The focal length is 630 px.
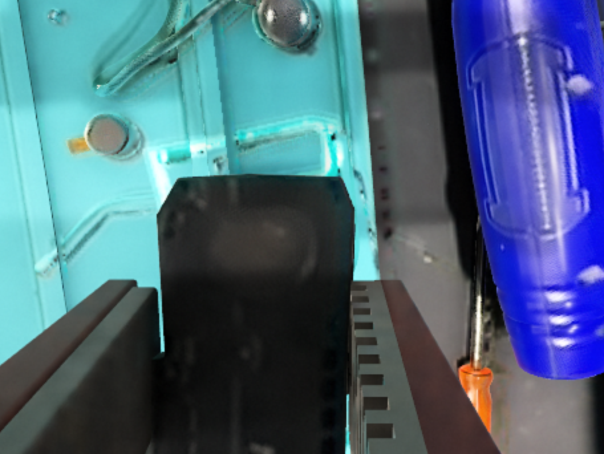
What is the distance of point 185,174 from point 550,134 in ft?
0.295

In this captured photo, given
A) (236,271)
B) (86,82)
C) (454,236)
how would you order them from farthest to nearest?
(454,236) → (86,82) → (236,271)

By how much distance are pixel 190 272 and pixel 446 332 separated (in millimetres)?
126

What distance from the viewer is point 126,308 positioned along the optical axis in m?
0.074

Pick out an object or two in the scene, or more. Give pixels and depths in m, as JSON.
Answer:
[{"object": "round vibration motor", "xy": [101, 128], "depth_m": 0.152}, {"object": "small round component", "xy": [278, 29], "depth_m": 0.158}]

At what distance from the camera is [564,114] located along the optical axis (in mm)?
146

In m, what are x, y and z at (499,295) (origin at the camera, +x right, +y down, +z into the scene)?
(0.055, 0.019, 0.173)

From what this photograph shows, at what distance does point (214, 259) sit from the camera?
0.260 feet

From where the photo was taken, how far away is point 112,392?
6.5 cm

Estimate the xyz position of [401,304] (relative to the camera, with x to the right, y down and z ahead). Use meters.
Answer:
(0.011, 0.009, 0.073)

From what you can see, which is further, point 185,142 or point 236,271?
point 185,142

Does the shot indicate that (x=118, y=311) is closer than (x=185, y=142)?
Yes

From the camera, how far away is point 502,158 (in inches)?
6.08

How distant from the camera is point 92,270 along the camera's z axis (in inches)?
6.28

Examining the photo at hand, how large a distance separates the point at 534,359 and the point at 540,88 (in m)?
0.071

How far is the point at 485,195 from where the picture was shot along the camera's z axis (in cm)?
16.4

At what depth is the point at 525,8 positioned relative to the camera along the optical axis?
144mm
